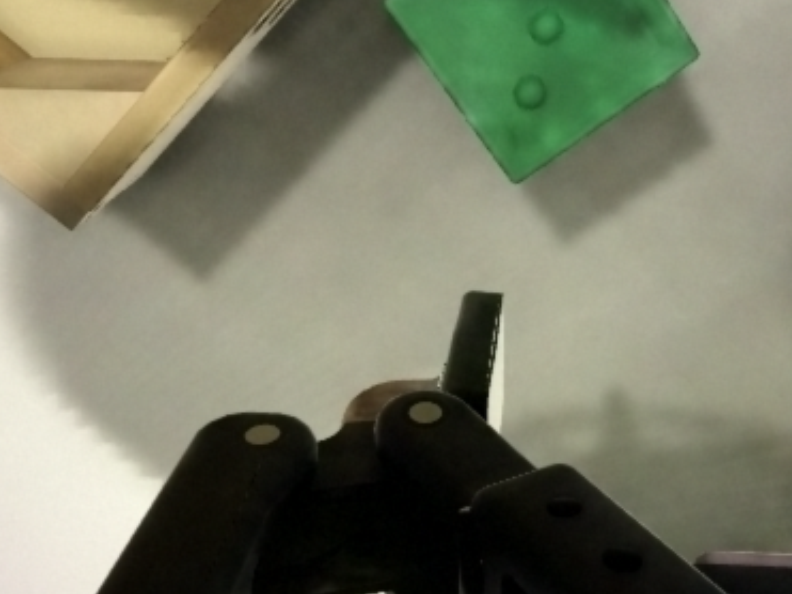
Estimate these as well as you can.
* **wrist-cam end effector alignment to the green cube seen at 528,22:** 3.6 cm to the left, 4.3 cm up
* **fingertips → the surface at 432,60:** 9.4 cm
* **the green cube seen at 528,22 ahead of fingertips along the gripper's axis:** 6.9 cm
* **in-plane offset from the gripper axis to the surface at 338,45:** 9.2 cm to the left, 3.0 cm up
